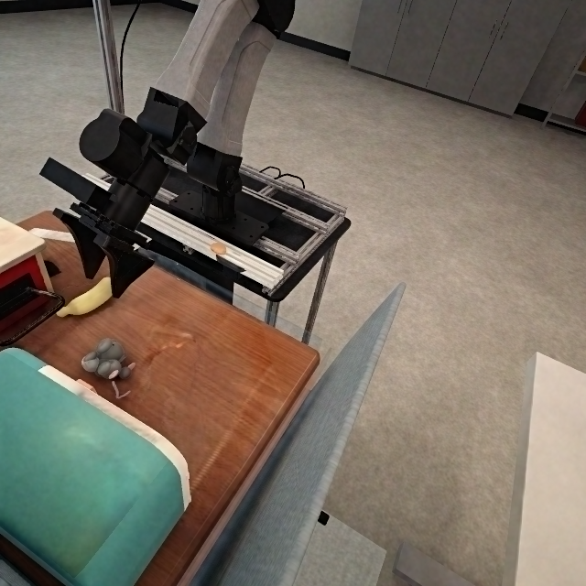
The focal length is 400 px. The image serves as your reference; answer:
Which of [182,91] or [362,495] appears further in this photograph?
[362,495]

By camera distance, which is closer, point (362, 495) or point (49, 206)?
point (362, 495)

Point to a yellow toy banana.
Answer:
(91,304)

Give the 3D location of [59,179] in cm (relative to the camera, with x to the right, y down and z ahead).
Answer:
(-28.1, -13.8, 48.3)

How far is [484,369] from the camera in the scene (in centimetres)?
154.5

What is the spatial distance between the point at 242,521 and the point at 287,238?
54.7 centimetres

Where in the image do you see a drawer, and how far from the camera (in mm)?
(26,293), 554 mm

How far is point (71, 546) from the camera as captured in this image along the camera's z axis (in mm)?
270

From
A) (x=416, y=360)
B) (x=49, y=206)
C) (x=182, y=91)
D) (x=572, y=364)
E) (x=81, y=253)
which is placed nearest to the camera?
(x=182, y=91)

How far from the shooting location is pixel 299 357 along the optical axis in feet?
1.983

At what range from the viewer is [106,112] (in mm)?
488

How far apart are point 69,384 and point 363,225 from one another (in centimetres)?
194.2

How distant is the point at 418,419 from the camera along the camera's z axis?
1337 mm

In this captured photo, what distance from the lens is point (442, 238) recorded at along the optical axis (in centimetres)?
218.5

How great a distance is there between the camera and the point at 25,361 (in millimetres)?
363

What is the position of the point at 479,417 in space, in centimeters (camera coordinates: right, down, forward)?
(64.3, 42.8, 138.3)

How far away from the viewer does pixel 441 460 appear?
49.04 inches

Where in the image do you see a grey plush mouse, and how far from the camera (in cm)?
(100, 358), 52.1 cm

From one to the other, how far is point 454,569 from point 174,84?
4.102 feet

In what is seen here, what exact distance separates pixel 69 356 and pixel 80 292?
0.412 feet
